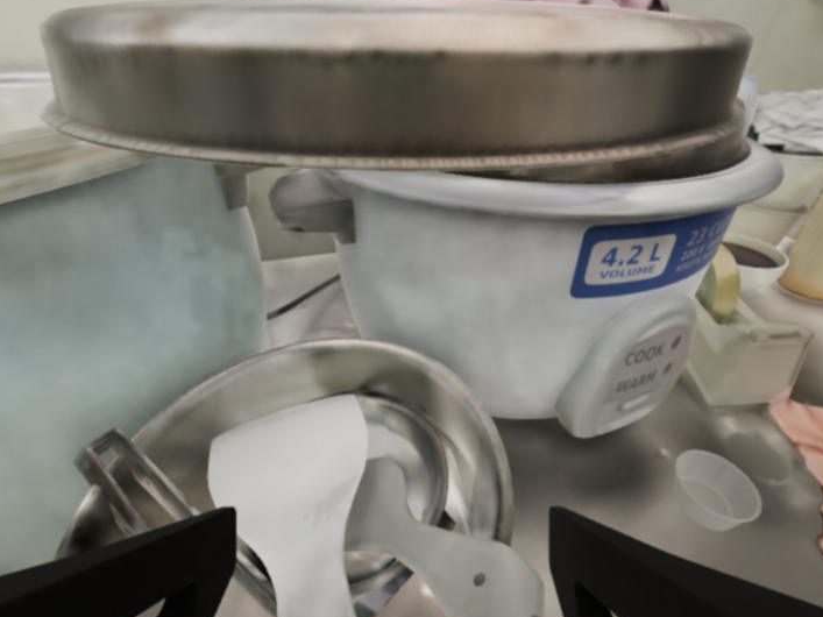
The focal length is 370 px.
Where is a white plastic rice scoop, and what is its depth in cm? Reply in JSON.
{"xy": [479, 588], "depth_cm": 13.1}
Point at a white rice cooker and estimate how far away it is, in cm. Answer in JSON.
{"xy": [459, 283], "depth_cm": 23.2}
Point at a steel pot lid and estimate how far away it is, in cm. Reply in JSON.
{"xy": [516, 98], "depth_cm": 10.7}
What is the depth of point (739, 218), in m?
0.576
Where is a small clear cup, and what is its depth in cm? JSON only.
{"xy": [695, 487], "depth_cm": 28.9}
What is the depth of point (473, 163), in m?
0.105
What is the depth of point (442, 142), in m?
0.108
